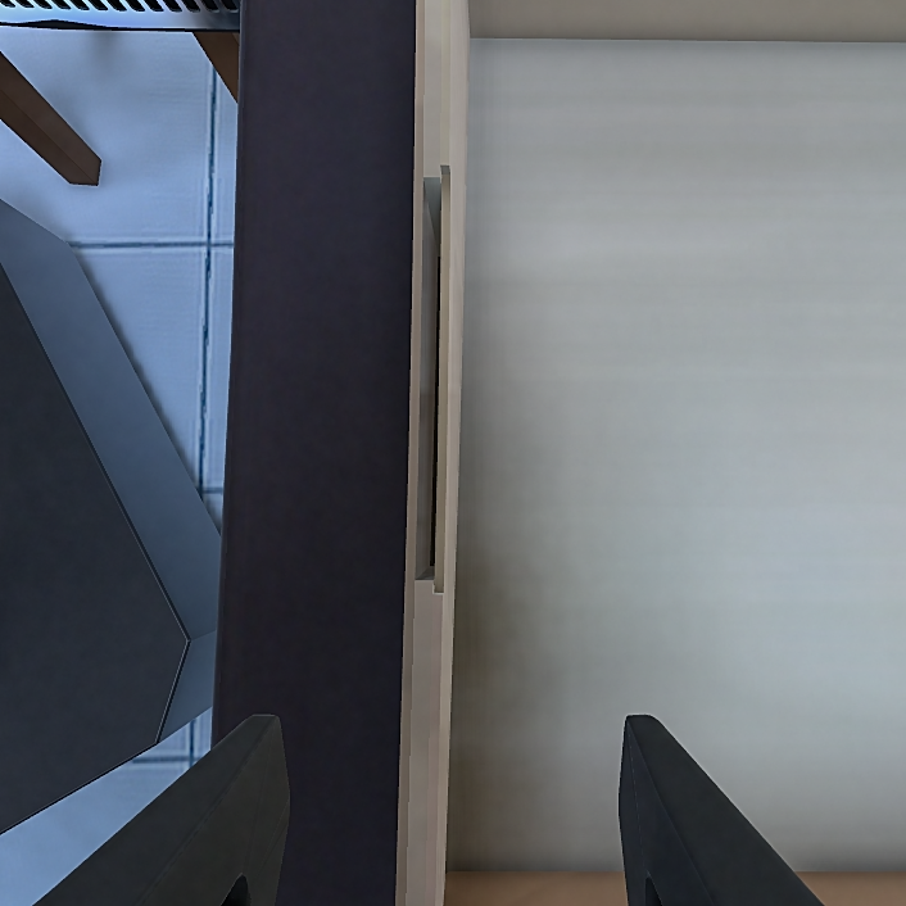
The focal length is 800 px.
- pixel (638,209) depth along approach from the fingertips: 13 cm
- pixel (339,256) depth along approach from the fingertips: 13 cm
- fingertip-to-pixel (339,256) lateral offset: 3 cm left
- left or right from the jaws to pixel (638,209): Right
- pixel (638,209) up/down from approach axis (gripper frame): 4 cm up
